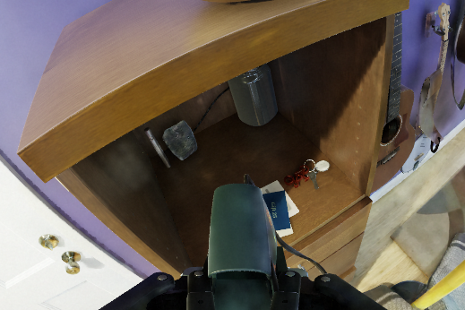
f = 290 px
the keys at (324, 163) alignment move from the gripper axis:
6.0 inches right, then 0.2 inches up
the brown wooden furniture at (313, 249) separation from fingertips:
13.6 inches
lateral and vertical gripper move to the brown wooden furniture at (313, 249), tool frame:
4.6 inches right, then 5.5 inches down
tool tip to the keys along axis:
15.0 inches
